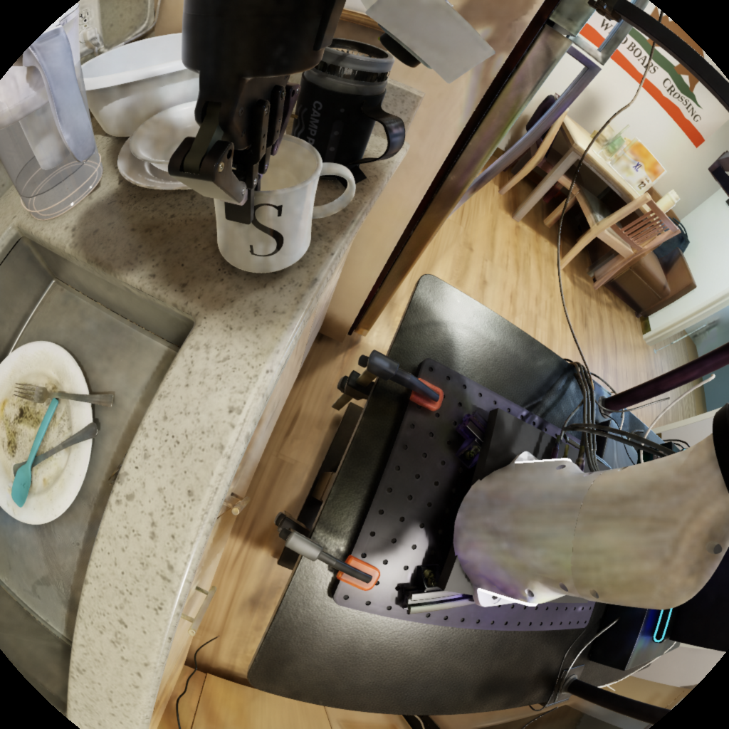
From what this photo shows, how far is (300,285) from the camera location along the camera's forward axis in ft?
1.015

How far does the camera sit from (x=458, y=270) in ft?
5.138

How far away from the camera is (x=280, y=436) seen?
1.057m

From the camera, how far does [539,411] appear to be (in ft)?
1.414

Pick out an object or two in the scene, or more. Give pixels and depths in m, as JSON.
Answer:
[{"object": "white mug", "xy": [291, 198], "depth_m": 0.215}, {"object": "metal utensil", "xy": [106, 400], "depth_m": 0.322}, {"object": "water filter pitcher", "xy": [77, 168], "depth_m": 0.224}]

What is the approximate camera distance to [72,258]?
0.840ft

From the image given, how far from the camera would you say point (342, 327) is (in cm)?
113.1

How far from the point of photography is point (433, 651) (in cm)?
27.1

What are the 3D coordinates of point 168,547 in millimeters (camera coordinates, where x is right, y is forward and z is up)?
(-160, 196, -149)

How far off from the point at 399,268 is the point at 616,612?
0.949m

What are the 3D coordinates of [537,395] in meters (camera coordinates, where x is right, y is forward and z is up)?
(0.268, 0.441, -0.048)

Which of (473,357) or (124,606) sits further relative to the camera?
(473,357)

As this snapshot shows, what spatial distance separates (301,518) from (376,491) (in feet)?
2.346

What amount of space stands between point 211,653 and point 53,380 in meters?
1.066

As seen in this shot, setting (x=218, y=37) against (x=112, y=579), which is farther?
(x=112, y=579)

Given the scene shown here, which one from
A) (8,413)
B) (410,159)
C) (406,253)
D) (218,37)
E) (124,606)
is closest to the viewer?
(218,37)

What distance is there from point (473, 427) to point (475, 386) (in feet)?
0.223

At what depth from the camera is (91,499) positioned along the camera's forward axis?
295 mm
